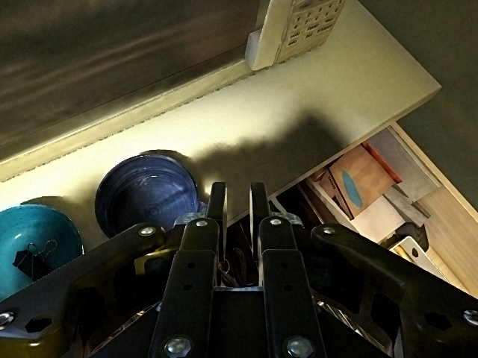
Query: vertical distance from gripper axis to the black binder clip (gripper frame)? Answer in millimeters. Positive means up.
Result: -150
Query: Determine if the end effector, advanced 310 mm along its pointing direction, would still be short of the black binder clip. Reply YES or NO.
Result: NO
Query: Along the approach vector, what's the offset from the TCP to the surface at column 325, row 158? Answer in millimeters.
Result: 280
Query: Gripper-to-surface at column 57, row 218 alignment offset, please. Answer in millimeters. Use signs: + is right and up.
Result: -197, -111
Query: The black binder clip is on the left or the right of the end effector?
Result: left
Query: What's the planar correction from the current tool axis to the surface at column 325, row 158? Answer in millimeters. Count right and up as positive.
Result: 114, -79
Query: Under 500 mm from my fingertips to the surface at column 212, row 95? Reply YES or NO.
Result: YES
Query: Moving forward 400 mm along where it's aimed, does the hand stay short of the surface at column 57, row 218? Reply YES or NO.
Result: NO
